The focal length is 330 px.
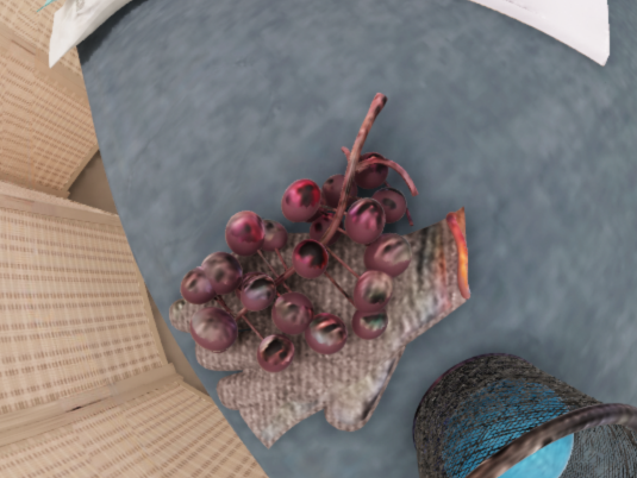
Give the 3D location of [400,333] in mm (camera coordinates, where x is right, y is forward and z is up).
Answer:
(40, 152, -46)

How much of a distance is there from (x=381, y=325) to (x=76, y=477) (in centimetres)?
66.8

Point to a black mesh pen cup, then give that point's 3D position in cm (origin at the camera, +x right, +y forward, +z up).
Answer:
(436, 410), at (5.2, 12.6, -7.7)

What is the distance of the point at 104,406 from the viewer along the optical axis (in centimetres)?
62.7

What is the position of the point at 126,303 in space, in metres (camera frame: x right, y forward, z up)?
(-0.594, 0.892, -0.207)

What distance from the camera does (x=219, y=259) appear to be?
0.142 m

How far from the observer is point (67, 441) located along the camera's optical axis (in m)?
0.448

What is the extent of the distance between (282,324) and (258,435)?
8.0cm

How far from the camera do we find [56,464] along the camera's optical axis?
1.230 ft

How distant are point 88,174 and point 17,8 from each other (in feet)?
2.523

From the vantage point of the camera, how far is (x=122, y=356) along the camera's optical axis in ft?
2.578

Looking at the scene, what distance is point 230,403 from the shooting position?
0.546ft

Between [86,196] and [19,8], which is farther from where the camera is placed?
[86,196]

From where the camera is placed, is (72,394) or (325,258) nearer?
(325,258)

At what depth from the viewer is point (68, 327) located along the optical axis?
0.639 meters

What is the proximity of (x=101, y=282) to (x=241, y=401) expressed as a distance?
88.0 cm

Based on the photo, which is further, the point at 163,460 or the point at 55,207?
the point at 55,207

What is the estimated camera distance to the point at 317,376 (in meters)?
0.157
